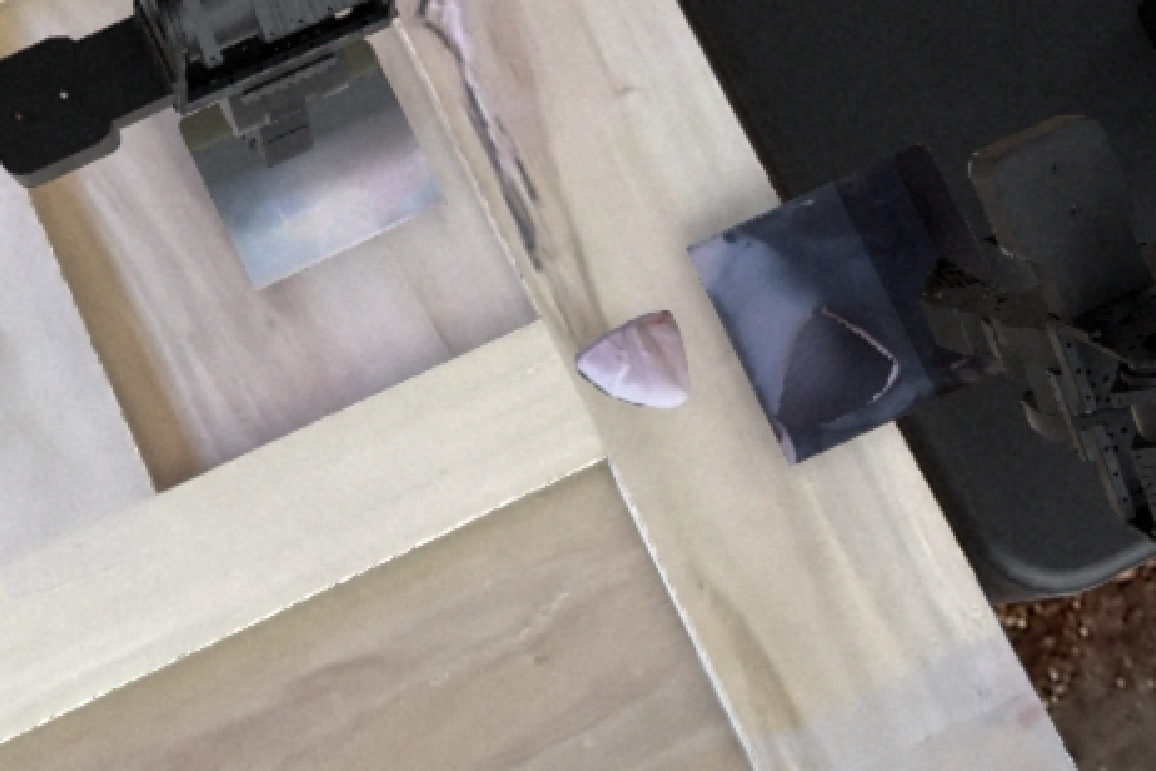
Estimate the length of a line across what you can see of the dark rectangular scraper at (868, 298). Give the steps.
Physical size ≈ 13.3 cm
Edge pixels: (738, 357), (980, 248)
Size in pixels = √((980 - 738)² + (357 - 248)²) = 265 px
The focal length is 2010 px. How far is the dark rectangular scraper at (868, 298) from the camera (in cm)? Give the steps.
Distance = focal length × physical size / size in pixels = 2010 × 13.3 / 265 = 100.9 cm
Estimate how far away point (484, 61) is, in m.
1.053
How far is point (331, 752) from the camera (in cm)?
99.0
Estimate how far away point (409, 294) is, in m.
1.039
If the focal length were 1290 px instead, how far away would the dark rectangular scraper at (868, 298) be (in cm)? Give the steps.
Distance = focal length × physical size / size in pixels = 1290 × 13.3 / 265 = 64.7 cm
